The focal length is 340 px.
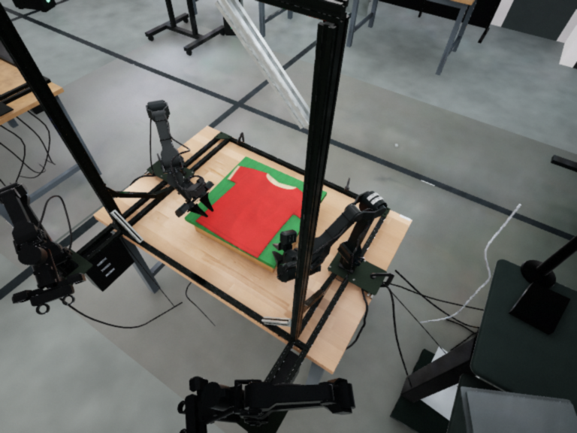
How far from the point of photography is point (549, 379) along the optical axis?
46.88 inches

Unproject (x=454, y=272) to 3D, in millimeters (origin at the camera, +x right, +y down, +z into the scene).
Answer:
(1099, 370, 2263)

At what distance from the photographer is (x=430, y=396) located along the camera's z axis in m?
1.73

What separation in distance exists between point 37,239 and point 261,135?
87.58 inches

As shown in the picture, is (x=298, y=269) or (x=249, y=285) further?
(x=249, y=285)

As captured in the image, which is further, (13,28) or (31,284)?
(31,284)

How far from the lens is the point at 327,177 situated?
9.100 feet

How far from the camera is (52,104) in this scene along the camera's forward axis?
3.254 feet

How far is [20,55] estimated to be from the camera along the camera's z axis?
2.866 feet

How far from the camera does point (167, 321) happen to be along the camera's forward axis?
6.595 ft

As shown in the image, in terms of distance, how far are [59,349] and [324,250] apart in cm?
172.0

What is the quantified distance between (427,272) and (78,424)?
213.5cm

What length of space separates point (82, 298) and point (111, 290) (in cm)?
16.8

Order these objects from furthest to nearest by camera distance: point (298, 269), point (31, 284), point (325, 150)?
point (31, 284) → point (298, 269) → point (325, 150)

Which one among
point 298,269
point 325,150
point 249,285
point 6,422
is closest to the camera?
point 325,150

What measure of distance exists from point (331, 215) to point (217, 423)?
117.7cm

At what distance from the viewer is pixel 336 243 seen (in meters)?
1.48

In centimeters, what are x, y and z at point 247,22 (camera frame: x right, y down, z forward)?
(-5.2, -24.7, 43.8)

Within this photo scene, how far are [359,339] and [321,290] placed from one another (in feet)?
2.85

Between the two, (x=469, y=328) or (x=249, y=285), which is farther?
(x=469, y=328)

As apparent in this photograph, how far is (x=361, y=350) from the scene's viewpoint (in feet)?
6.36

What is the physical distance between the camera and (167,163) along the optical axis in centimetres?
128.0

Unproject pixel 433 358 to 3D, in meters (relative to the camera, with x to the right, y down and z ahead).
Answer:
(0.781, 0.764, 1.849)
